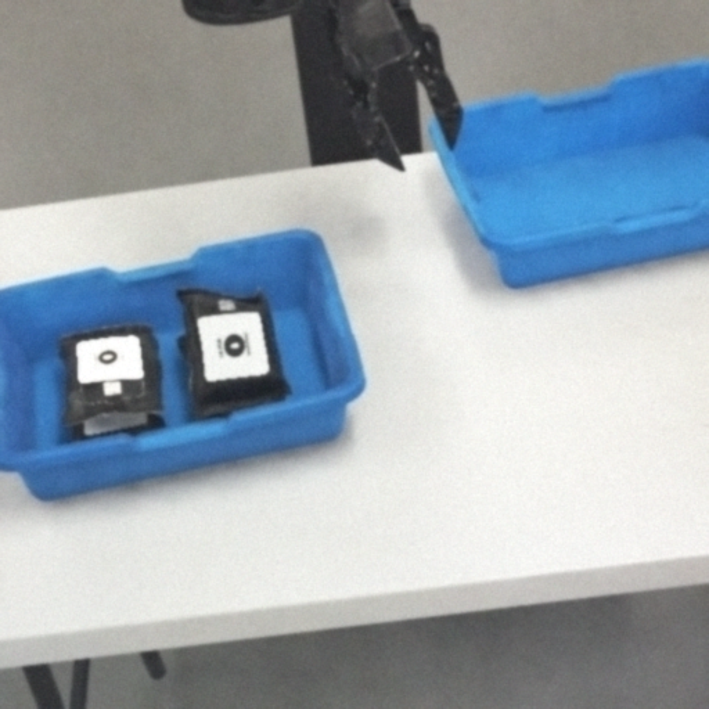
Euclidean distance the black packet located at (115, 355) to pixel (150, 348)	4 centimetres
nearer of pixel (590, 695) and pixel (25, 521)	Pixel (25, 521)
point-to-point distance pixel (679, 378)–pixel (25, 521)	58 centimetres
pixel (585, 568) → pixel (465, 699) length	87 centimetres
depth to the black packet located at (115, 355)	134 centimetres
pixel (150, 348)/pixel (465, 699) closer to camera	Pixel (150, 348)
